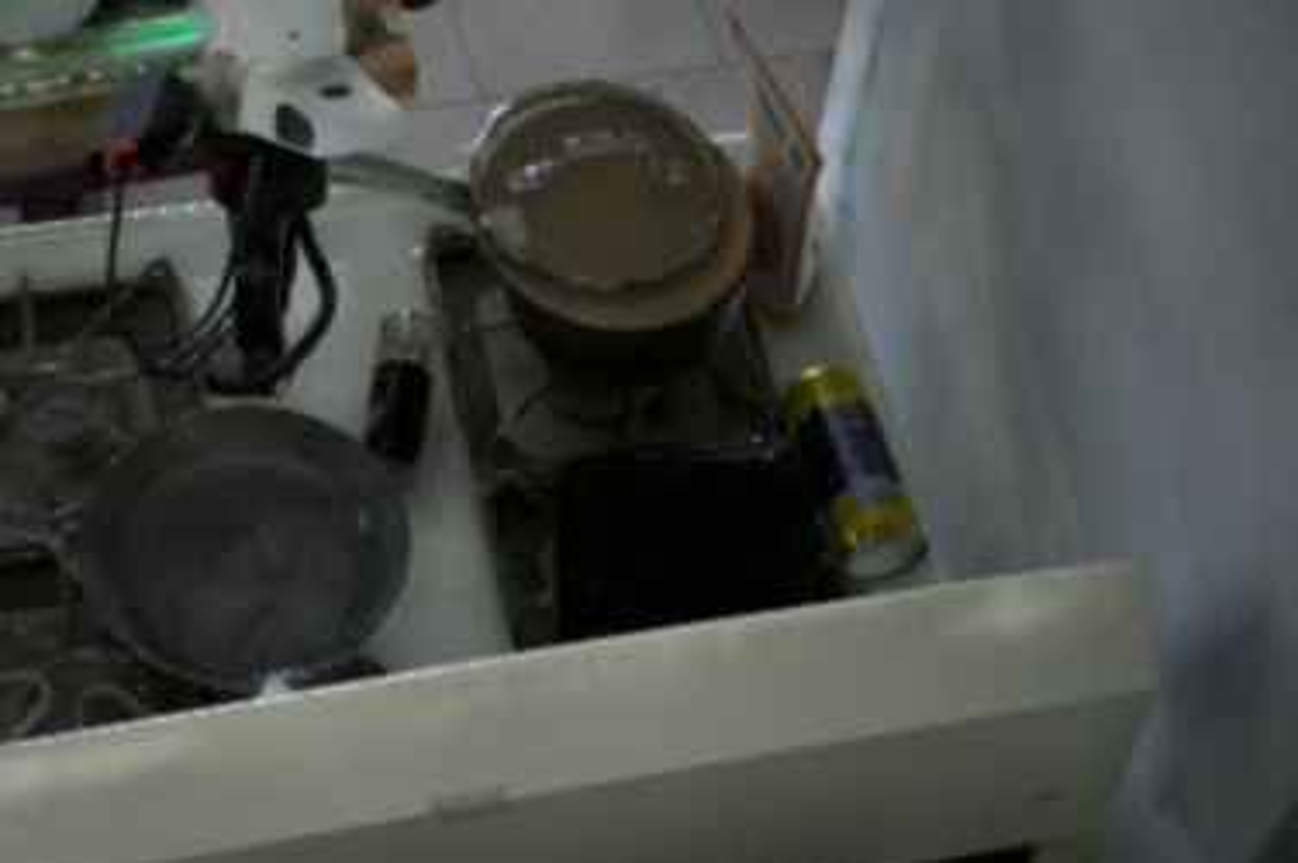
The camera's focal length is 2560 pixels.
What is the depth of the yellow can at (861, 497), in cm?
169.9
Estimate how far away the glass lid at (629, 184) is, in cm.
168.7
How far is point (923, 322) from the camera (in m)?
1.843
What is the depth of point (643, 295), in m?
1.643
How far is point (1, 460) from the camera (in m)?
1.738
